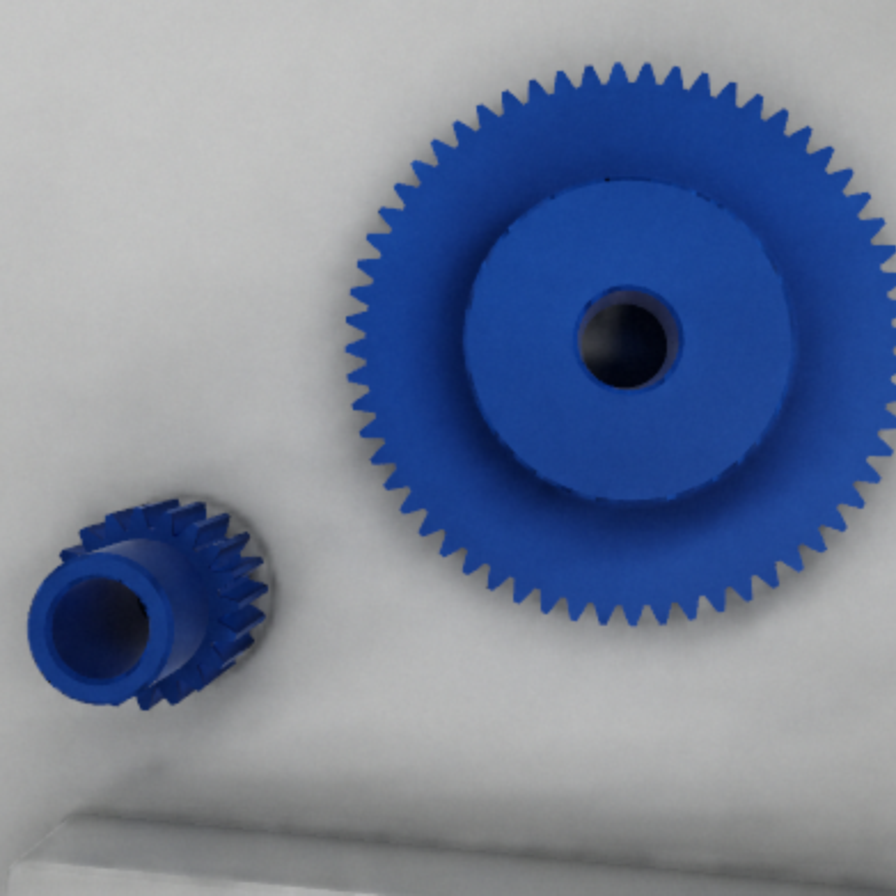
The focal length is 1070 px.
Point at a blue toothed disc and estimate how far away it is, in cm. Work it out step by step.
Position in the image: (814, 303)
Edge pixels: (630, 83), (630, 625)
Span in pixels = 625 - 83 = 542 px
True span ~ 6.0 cm
Distance = focal length * true span / span in pixels = 1070 * 6.0 / 542 = 11.8 cm
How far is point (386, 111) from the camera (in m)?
0.131
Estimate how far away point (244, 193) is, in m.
0.132
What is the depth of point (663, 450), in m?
0.108
